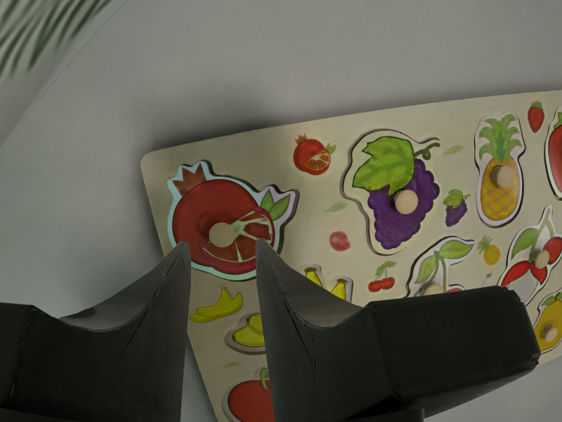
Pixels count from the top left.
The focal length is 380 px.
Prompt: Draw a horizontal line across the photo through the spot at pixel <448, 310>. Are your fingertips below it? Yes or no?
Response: No.

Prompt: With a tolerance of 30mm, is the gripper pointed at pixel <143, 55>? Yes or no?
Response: no

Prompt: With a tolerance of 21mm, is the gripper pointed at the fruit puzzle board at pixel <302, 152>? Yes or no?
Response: no

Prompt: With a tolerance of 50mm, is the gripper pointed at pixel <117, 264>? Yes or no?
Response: no

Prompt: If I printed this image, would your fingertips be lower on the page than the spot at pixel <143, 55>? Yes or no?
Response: Yes.

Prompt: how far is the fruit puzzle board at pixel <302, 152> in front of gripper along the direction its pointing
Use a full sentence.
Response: Projected onto the approach axis, the distance from the fingertips to the fruit puzzle board at pixel <302, 152> comes to 55mm.

